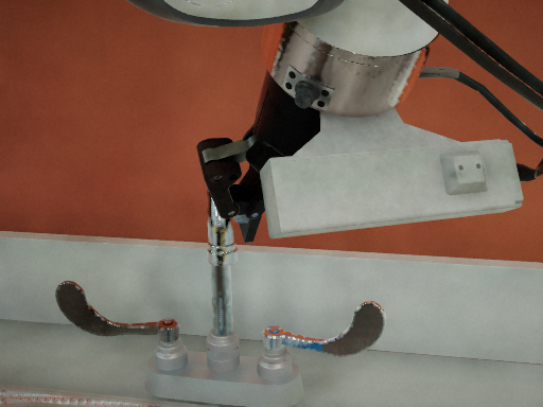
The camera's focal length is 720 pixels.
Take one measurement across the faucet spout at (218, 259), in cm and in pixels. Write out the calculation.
Real span ≈ 2.2 cm
Endpoints: (207, 259), (237, 259)
Apparent span = 237 - 207 = 30 px
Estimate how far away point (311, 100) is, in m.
0.360
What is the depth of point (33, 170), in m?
0.781
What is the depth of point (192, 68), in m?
0.709
